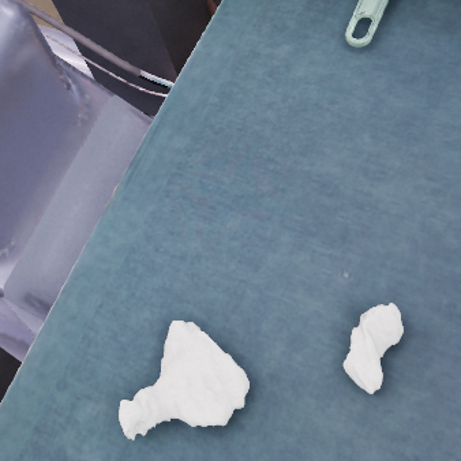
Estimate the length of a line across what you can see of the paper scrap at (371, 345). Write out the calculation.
True span ≈ 5.6 cm
Opposite edges: (356, 383), (389, 304)
Span in the image = √((389 - 356)² + (383 - 304)²) = 86 px
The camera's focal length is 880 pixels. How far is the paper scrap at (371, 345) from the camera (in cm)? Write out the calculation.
Depth = focal length × true span / span in the image = 880 × 5.6 / 86 = 57.3 cm
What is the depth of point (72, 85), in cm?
91.1
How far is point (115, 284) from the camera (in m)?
0.67
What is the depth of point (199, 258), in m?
0.66
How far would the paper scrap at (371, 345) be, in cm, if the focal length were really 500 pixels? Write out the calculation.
Depth = focal length × true span / span in the image = 500 × 5.6 / 86 = 32.6 cm
